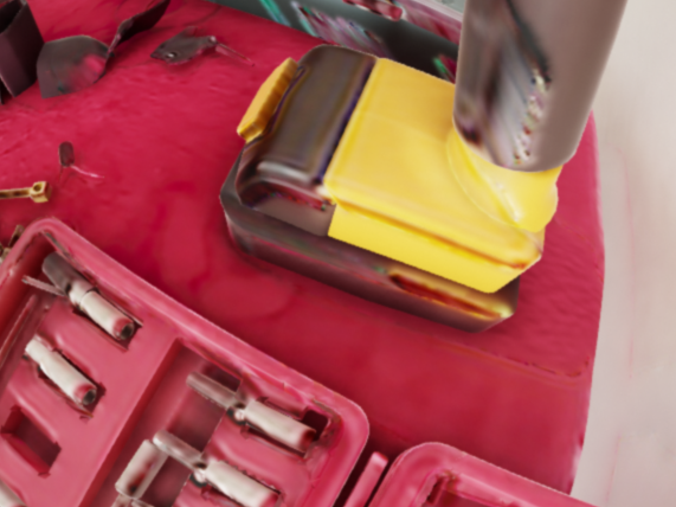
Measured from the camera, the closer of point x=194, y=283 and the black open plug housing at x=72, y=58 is point x=194, y=283.
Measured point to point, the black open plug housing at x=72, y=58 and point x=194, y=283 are 12.5 cm apart.
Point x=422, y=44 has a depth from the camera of 15.6 cm.
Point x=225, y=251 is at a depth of 13.1 cm.
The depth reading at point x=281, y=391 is 10.2 cm.
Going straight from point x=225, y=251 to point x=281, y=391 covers 5.1 cm.
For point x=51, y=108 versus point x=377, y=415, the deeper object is point x=51, y=108.
